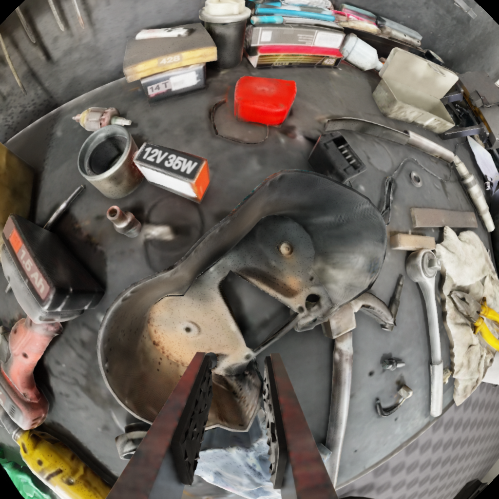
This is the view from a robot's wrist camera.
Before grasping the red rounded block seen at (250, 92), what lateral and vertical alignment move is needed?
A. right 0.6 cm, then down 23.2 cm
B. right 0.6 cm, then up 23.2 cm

B

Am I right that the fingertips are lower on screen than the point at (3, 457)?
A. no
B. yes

A

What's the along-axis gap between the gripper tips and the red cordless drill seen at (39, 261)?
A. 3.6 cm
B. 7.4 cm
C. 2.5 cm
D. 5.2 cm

A

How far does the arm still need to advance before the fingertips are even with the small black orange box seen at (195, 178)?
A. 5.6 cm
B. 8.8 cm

B

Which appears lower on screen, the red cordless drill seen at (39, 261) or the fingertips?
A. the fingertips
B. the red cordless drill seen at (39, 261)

A

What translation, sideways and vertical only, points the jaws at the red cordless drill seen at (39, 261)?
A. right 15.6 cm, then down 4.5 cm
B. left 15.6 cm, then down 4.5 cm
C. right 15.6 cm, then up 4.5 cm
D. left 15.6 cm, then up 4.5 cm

D

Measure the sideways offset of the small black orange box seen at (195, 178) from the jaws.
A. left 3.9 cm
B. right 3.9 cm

A

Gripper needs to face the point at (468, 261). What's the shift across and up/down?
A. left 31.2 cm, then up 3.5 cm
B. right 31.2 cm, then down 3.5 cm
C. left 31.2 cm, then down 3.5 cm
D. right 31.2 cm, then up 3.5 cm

D

